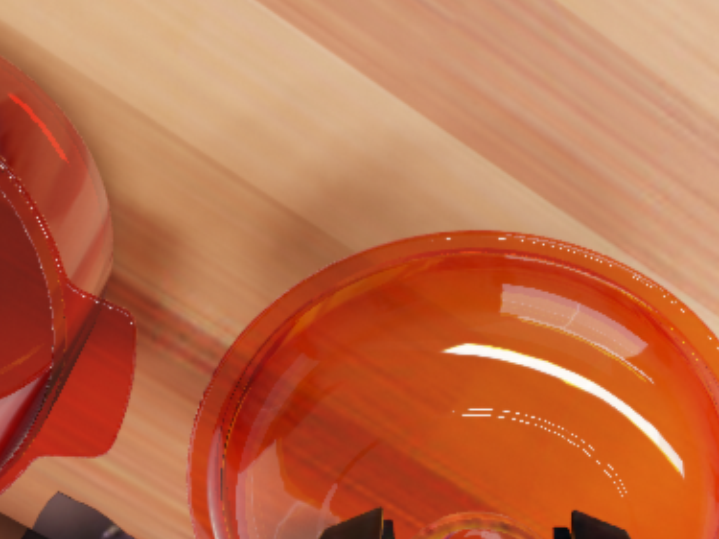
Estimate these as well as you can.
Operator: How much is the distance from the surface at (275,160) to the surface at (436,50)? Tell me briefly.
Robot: Close to 1.4 inches.
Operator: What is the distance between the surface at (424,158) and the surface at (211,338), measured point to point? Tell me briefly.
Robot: Somewhere around 2.1 inches.
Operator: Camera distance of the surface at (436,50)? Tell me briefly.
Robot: That's 8.0 inches.
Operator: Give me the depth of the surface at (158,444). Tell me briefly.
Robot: About 9.4 inches.
